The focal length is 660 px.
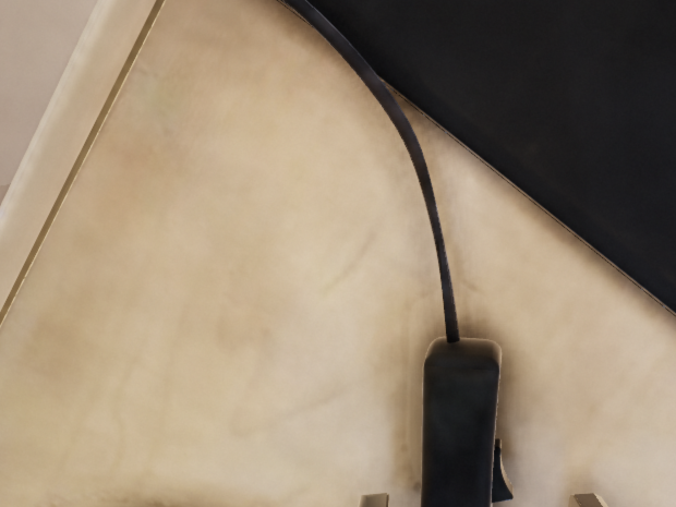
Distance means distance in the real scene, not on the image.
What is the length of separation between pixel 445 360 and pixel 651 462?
5.7cm

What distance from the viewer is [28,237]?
169mm

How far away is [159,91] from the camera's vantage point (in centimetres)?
15.8

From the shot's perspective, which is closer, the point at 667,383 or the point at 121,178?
the point at 667,383

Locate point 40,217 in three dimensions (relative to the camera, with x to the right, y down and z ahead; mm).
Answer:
(-71, -8, 168)

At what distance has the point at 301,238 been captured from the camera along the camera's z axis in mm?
156

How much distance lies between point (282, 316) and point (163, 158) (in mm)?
46

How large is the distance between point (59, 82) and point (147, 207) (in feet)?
0.109

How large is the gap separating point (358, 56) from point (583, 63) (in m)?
0.045

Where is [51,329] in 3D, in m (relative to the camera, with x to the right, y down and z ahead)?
(-0.073, 0.020, 0.178)

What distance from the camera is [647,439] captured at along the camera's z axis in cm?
14.3

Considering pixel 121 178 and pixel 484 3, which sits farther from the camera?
pixel 121 178

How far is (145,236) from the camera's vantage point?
0.166 metres

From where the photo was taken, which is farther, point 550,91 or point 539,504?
point 539,504

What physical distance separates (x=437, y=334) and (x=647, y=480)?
0.197 ft

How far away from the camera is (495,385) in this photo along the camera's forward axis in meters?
0.131

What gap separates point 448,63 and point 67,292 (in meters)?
0.110

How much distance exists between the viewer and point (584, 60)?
129 mm

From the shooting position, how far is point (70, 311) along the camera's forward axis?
0.576 feet

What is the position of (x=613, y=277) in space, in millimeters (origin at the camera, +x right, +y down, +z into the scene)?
(60, 5, 138)

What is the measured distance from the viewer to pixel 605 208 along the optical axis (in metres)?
0.133
